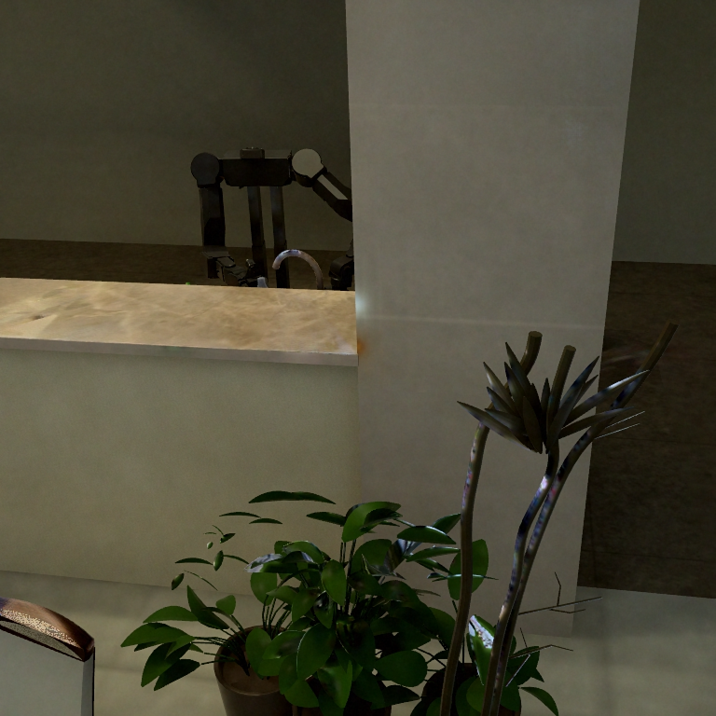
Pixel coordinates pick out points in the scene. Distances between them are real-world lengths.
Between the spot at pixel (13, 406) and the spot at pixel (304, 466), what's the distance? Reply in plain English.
The Euclidean distance from the spot at pixel (13, 406) to the spot at pixel (304, 466) measures 101 cm.

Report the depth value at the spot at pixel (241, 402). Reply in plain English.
The distance from the camera to the spot at pixel (241, 402) is 294 cm.

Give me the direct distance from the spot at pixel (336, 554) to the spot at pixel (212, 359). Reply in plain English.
The direct distance between the spot at pixel (336, 554) and the spot at pixel (212, 359) works out to 82 cm.

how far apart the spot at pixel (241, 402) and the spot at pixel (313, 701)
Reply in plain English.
The spot at pixel (313, 701) lies at a distance from the spot at pixel (241, 402) of about 102 cm.

